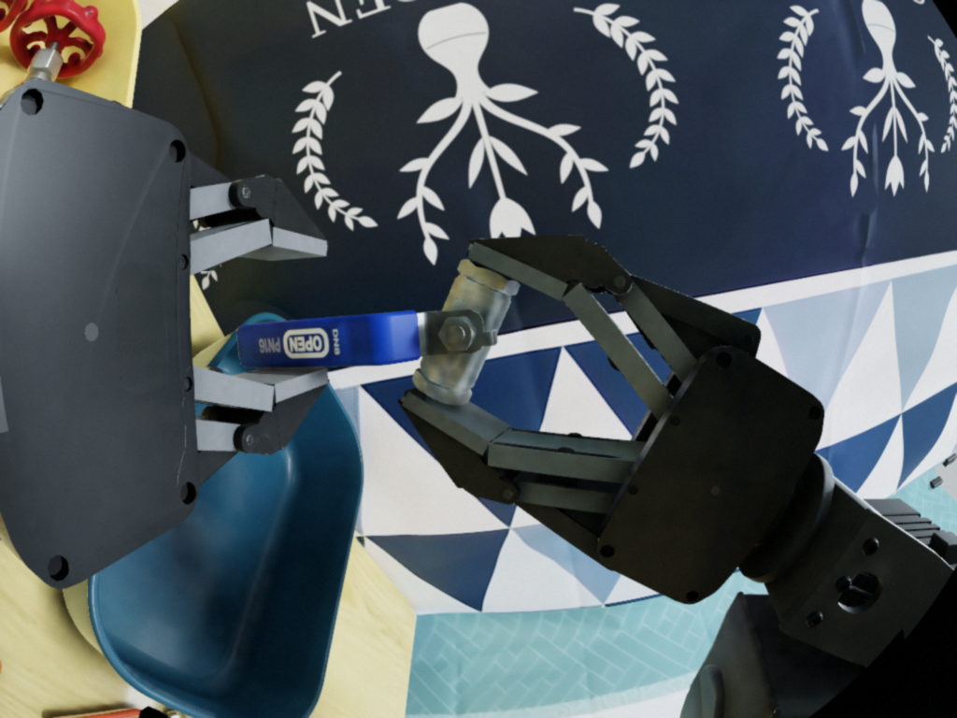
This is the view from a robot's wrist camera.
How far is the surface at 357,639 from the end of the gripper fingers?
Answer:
348 millimetres.
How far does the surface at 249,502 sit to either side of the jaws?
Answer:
Left: 108 millimetres.
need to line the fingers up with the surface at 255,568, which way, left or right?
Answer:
Left.
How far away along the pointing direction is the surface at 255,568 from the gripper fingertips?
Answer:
57 millimetres.
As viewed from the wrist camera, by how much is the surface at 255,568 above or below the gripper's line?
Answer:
Down: 179 millimetres.
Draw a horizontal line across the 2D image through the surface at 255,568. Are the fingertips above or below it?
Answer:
Above.
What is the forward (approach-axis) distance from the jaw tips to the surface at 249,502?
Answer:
79 millimetres.
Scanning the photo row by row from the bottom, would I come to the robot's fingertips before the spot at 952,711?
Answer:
No.
